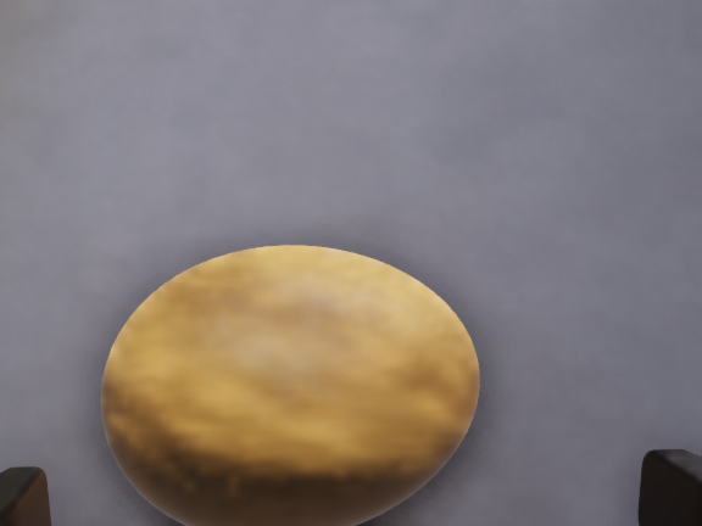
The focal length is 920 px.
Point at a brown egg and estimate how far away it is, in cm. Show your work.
Location: (285, 364)
Endpoints: (101, 385), (479, 385)
Size in pixels = 479 - 101 = 378 px
Actual size ~ 5.3 cm
Distance from the camera = focal length * actual size / size in pixels = 920 * 5.3 / 378 = 12.9 cm
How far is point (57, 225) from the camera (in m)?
0.180
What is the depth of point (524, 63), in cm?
18.6
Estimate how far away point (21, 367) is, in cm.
16.8
